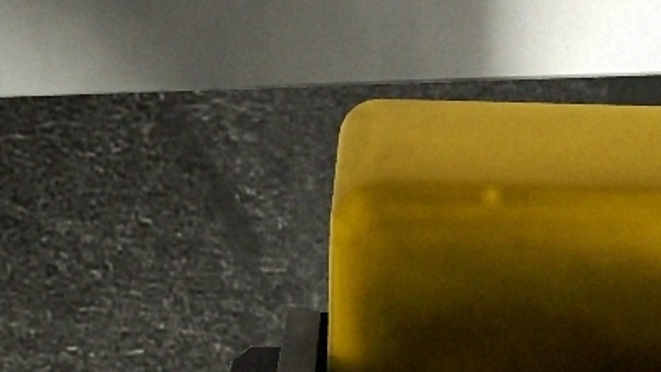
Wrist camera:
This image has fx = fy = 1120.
The point at (331, 338) and the point at (324, 93): which of them is farther from the lens? -> point at (324, 93)
Say the depth of the point at (460, 288). I need it in inches. No need to be exact. Digits only. -> 5
What's the depth of the point at (442, 237) in this frame (inches)? No need to be exact. Digits only. -> 5
From where the camera sits, does the point at (253, 271) lie nearer than the point at (610, 169)? -> no
What's the depth to the point at (252, 227) (inches)? No need to be exact. Digits only. -> 41
Length of the straight line joining the point at (324, 93) and the point at (460, 288) (inches)? No need to be exact. Digits only. -> 35
